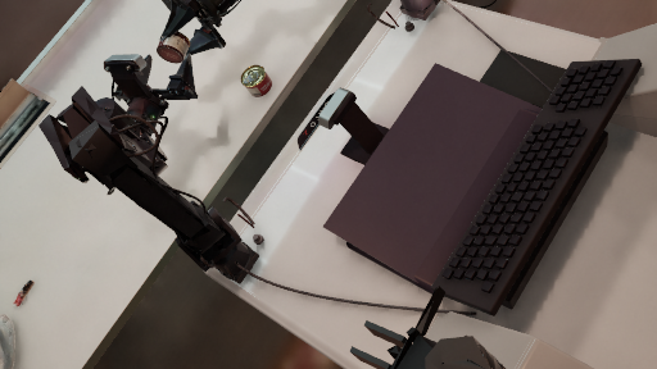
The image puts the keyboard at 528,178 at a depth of 91.7 cm.
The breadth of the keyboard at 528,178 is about 11.2 cm.
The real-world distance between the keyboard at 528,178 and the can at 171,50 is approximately 67.5 cm.
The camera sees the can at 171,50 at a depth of 117.1 cm.
